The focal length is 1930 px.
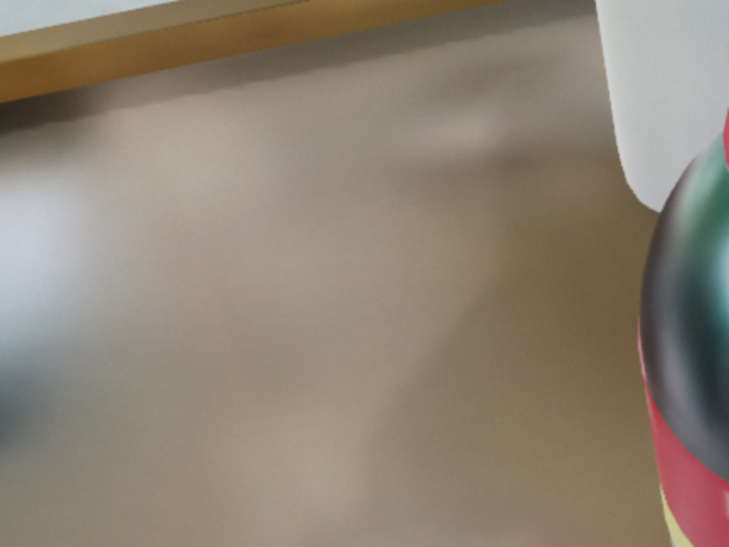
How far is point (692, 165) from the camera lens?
27.3 cm

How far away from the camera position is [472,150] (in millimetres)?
519

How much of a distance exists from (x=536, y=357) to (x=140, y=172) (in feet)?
0.422

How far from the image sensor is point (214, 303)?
50.9 cm

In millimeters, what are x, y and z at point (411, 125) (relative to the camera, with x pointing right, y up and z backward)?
(13, 41, -528)

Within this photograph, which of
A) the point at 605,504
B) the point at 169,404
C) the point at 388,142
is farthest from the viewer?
the point at 388,142

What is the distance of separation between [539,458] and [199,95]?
0.154 metres

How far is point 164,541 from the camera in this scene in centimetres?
47.4

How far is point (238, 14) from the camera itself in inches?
21.28

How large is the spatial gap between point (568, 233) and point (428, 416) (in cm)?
6.3

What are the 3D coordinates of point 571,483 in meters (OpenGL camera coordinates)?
(0.049, -0.050, -0.460)

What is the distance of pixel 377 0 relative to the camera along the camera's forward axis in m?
0.540

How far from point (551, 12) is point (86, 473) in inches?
7.13

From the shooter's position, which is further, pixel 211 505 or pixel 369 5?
pixel 369 5

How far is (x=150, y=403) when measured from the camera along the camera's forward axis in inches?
19.52

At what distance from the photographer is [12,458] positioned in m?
0.495

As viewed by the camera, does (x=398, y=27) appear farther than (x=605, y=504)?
Yes

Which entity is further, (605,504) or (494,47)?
(494,47)

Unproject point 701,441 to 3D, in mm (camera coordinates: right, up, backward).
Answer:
(49, -24, -277)

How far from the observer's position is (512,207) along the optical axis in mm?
507

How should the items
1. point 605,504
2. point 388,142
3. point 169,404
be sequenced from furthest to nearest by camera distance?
1. point 388,142
2. point 169,404
3. point 605,504

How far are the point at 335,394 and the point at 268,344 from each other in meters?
0.025

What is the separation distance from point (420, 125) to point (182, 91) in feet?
0.234
